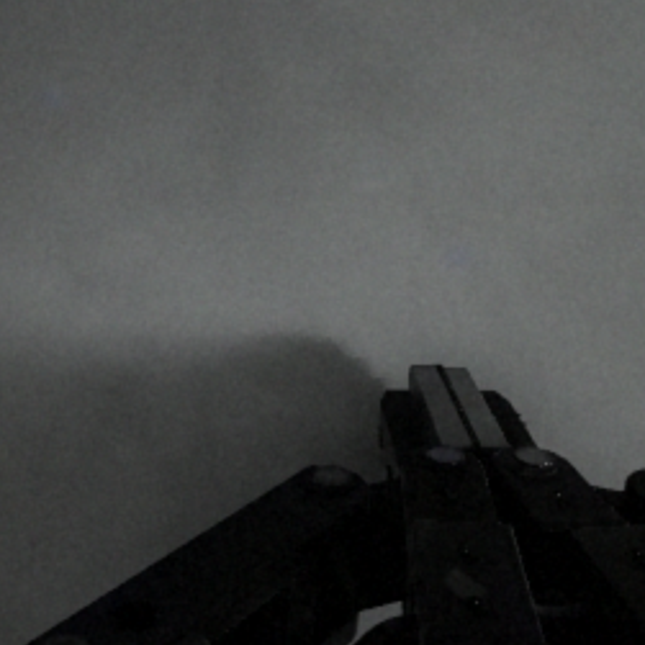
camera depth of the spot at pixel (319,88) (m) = 0.250
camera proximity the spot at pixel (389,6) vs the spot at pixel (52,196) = spot at pixel (52,196)
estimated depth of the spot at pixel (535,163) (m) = 0.231
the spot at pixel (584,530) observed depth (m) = 0.101
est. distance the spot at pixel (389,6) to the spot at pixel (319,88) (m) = 0.049
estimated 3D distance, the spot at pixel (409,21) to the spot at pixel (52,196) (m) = 0.132
